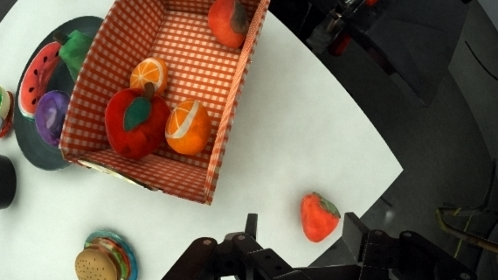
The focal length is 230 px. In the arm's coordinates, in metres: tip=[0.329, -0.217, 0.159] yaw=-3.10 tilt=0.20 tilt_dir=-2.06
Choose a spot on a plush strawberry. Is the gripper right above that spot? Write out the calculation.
Plush strawberry: at (321, 214)
Going straight down, the gripper lands at: (276, 199)
Offset right in the picture ≈ 0.044 m
Offset up in the picture ≈ -0.011 m
Picture right, in the arm's axes = (cos(yaw), sin(yaw)) = (cos(-3.10), sin(-3.10)) = (-0.999, -0.042)
Picture up, in the arm's axes = (-sin(yaw), cos(yaw)) = (0.042, -0.999)
Move = offset right × picture right + offset up × picture up = 0.044 × (-0.999, -0.042) + (-0.011) × (0.042, -0.999) = (-0.044, 0.009) m
New position = tip + move = (0.329, -0.217) + (-0.044, 0.009) = (0.285, -0.208) m
Distance to move = √((-0.044)² + 0.009²) = 0.045 m
Lined up (within 0.02 m)? 0.045 ≥ 0.02, so no
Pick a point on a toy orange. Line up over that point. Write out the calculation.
Toy orange: at (183, 120)
Going straight down, the gripper lands at: (276, 199)
Offset right in the picture ≈ -0.107 m
Offset up in the picture ≈ 0.091 m
Picture right, in the arm's axes = (cos(yaw), sin(yaw)) = (cos(-3.10), sin(-3.10)) = (-0.999, -0.042)
Picture up, in the arm's axes = (-sin(yaw), cos(yaw)) = (0.042, -0.999)
Move = offset right × picture right + offset up × picture up = -0.107 × (-0.999, -0.042) + 0.091 × (0.042, -0.999) = (0.111, -0.086) m
New position = tip + move = (0.329, -0.217) + (0.111, -0.086) = (0.440, -0.303) m
Distance to move = √(0.111² + (-0.086)²) = 0.140 m
Lined up before moving (within 0.02 m)? 0.140 ≥ 0.02, so no
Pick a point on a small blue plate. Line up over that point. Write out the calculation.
Small blue plate: at (133, 264)
Going straight down, the gripper lands at: (276, 199)
Offset right in the picture ≈ -0.201 m
Offset up in the picture ≈ -0.098 m
Picture right, in the arm's axes = (cos(yaw), sin(yaw)) = (cos(-3.10), sin(-3.10)) = (-0.999, -0.042)
Picture up, in the arm's axes = (-sin(yaw), cos(yaw)) = (0.042, -0.999)
Move = offset right × picture right + offset up × picture up = -0.201 × (-0.999, -0.042) + (-0.098) × (0.042, -0.999) = (0.197, 0.106) m
New position = tip + move = (0.329, -0.217) + (0.197, 0.106) = (0.526, -0.111) m
Distance to move = √(0.197² + 0.106²) = 0.224 m
Lined up before moving (within 0.02 m)? 0.224 ≥ 0.02, so no
